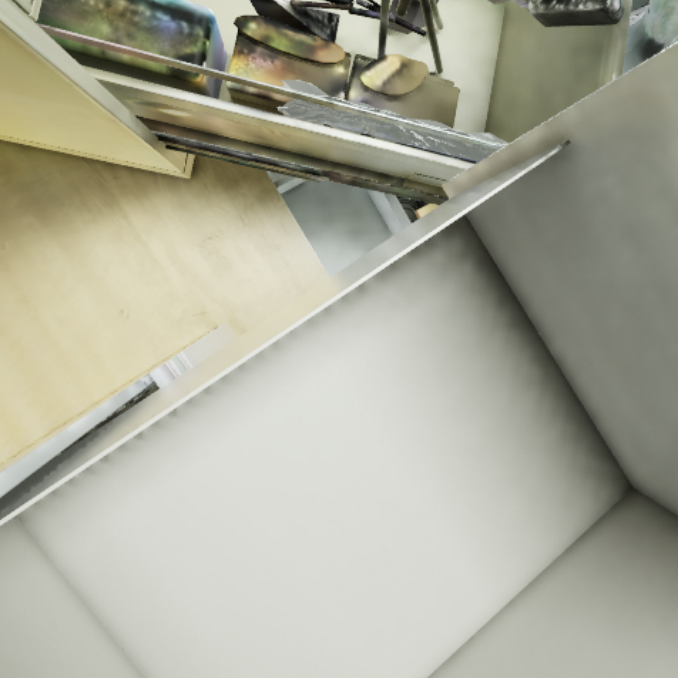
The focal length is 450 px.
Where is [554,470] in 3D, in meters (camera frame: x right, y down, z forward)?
(0.213, 0.124, 0.443)

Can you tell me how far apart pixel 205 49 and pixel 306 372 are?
1.174ft

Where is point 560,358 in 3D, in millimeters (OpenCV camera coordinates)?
(212, 16, 413)

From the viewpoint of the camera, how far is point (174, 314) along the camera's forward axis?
0.75 metres

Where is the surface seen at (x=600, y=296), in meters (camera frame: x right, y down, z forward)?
(0.179, -0.029, 0.285)

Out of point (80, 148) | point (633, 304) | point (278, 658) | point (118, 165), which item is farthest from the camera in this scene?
point (118, 165)

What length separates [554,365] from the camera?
1.403 ft

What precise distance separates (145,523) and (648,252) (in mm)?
413

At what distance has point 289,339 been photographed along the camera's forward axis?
404mm

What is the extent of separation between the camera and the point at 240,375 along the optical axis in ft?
1.33

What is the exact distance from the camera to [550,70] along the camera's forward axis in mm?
423

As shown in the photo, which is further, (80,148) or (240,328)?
(240,328)

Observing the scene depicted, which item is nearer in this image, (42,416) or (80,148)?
(80,148)

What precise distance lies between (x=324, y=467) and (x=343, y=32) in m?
0.54

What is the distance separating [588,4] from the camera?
23.4 centimetres

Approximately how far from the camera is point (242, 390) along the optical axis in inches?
16.03

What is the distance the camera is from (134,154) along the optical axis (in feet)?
1.97

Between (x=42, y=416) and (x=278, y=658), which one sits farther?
(x=42, y=416)

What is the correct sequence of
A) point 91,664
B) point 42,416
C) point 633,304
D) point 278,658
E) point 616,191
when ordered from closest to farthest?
point 616,191, point 633,304, point 91,664, point 278,658, point 42,416

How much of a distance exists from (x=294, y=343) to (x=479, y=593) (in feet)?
0.95

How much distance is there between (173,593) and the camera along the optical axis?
1.404ft

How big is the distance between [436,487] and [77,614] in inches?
11.24

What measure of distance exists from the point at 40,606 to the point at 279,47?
0.51m
